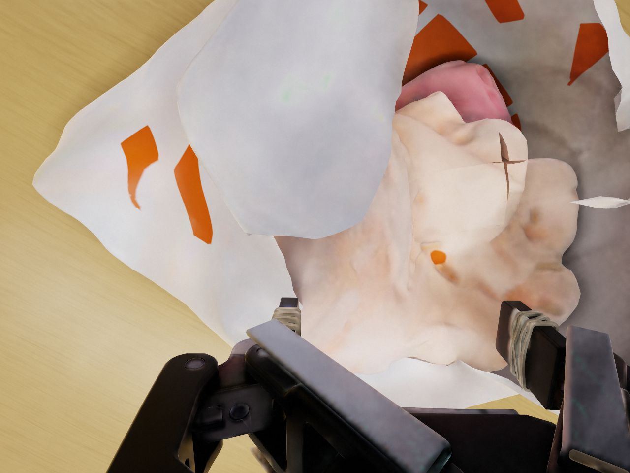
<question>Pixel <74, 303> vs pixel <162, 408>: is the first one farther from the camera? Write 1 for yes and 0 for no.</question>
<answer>1</answer>
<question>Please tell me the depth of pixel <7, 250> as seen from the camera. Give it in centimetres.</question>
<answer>33</answer>
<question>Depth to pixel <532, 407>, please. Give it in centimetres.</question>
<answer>37</answer>
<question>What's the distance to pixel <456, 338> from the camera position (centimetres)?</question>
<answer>23</answer>
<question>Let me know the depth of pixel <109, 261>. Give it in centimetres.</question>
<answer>33</answer>
